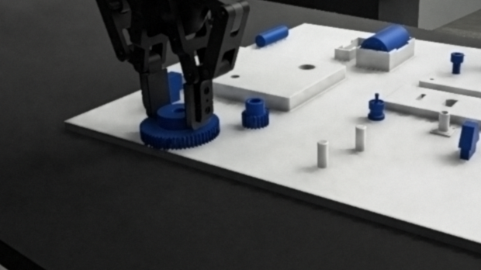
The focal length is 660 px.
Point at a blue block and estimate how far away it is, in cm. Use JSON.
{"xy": [468, 142], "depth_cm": 47.5}
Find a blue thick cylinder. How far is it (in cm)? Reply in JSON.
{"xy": [395, 32], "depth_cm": 69.7}
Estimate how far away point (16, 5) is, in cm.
99.7
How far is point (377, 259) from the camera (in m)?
0.376
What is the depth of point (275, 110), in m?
0.573
